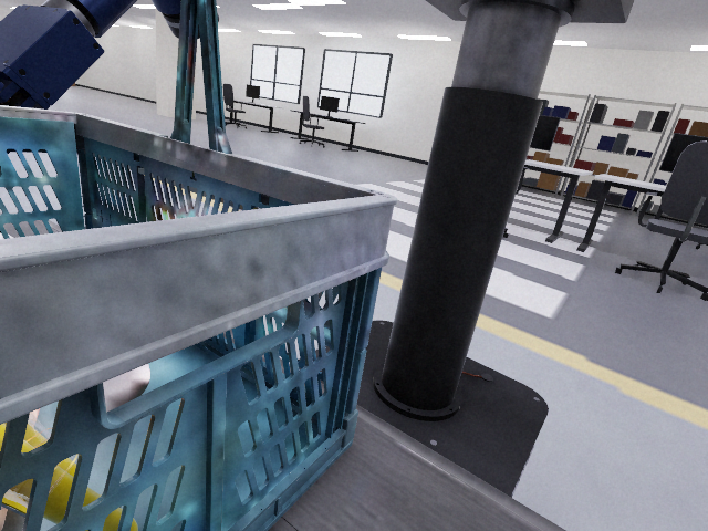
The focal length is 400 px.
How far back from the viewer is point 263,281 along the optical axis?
125mm

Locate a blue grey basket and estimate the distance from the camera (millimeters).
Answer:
(86, 329), 83 millimeters

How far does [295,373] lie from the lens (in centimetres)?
17.3

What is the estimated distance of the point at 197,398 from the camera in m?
0.13

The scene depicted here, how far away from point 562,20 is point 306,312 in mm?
644

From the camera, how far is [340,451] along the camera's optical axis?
229mm

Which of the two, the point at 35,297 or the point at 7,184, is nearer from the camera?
the point at 35,297

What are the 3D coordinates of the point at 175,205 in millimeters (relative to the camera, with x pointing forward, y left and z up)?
(279, 124, 42)

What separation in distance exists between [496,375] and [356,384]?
85.1cm

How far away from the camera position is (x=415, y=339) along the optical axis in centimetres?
75.4

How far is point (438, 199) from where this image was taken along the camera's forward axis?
674 millimetres

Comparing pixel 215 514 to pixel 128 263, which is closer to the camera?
pixel 128 263

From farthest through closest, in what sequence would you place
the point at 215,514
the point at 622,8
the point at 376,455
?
the point at 622,8 → the point at 376,455 → the point at 215,514

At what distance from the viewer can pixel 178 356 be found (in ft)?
0.94

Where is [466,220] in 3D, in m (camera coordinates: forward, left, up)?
(0.660, -0.184, 0.074)

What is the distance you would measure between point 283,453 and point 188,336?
0.11m

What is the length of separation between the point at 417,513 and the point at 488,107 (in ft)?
1.85

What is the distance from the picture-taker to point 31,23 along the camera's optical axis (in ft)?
1.16
